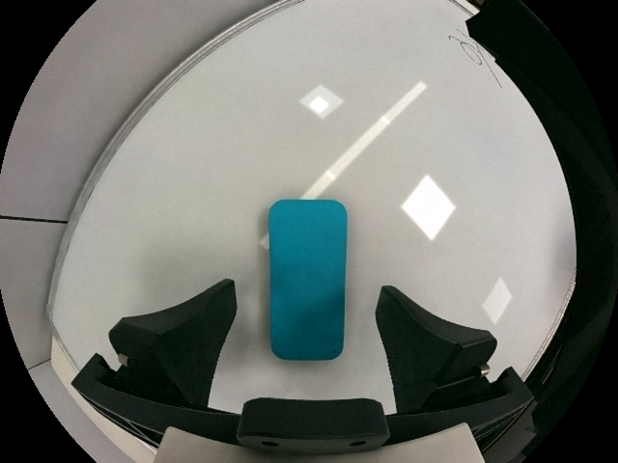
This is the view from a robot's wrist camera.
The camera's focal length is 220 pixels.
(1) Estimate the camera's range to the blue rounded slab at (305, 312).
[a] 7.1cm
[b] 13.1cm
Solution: [b]
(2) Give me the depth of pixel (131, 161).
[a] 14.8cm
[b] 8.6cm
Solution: [a]
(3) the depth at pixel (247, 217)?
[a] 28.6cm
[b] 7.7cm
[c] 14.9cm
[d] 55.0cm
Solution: [c]
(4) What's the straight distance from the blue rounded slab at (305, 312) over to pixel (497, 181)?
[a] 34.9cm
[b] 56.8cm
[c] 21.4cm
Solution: [c]
